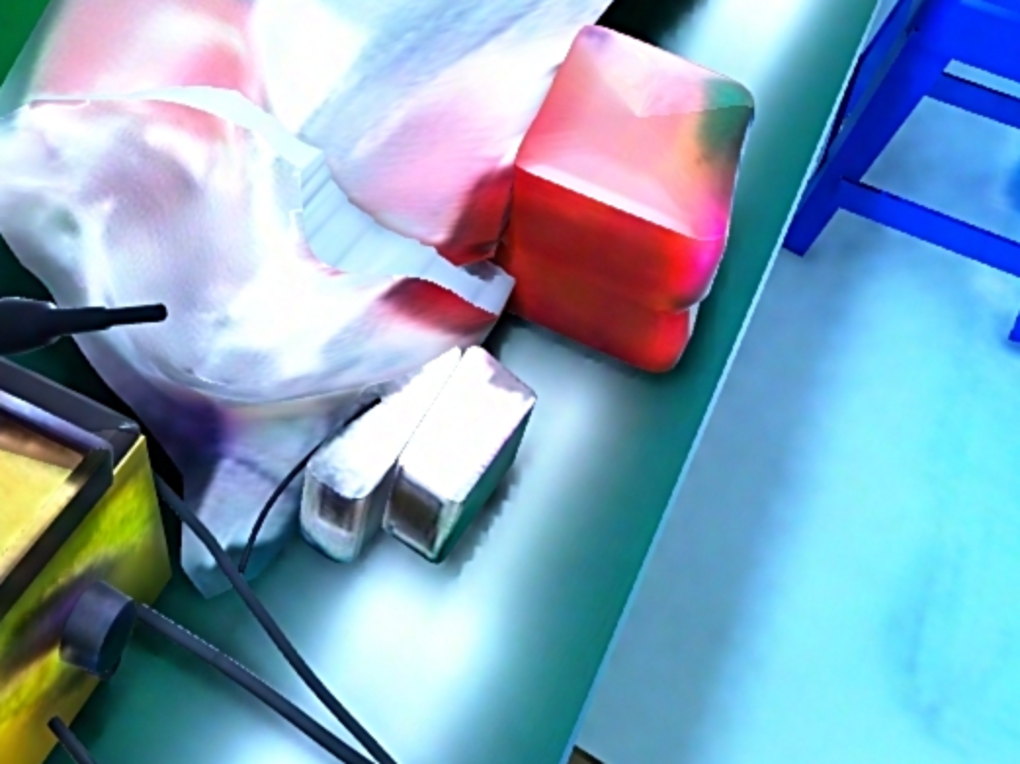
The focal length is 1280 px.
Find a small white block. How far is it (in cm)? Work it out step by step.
Pixel: (473, 436)
Opposite edges: (402, 543), (511, 372)
Size in pixels = √((511 - 402)² + (543 - 372)²) = 203 px
Real size ≈ 8.4 cm
Depth = focal length · real size / size in pixels = 1280 · 8.4 / 203 = 53.0 cm
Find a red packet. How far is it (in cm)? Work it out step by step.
Pixel: (630, 157)
Opposite edges: (566, 337), (678, 56)
Size in pixels = √((678 - 566)² + (337 - 56)²) = 302 px
Real size ≈ 14.9 cm
Depth = focal length · real size / size in pixels = 1280 · 14.9 / 302 = 63.2 cm
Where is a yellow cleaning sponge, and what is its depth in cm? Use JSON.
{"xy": [0, 505], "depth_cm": 40.7}
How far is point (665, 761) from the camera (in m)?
1.249
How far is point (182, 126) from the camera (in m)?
0.544
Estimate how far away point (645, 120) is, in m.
0.599
